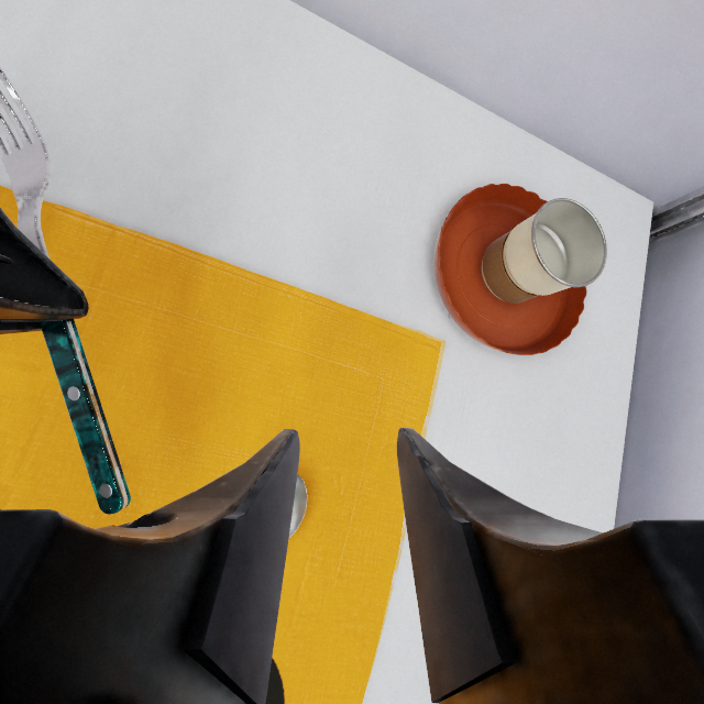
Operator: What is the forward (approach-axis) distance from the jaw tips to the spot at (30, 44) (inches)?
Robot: Close to 12.3in.
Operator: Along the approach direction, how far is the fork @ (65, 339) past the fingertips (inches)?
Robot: Approximately 2.1in.
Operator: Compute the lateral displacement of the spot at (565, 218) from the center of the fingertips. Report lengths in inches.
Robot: Should be 7.8in to the right.
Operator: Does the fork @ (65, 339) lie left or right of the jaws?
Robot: Going by the photo, left.
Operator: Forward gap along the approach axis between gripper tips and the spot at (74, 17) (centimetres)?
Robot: The spot at (74, 17): 34.4cm.
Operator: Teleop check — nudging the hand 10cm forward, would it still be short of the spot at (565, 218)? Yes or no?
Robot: Yes.
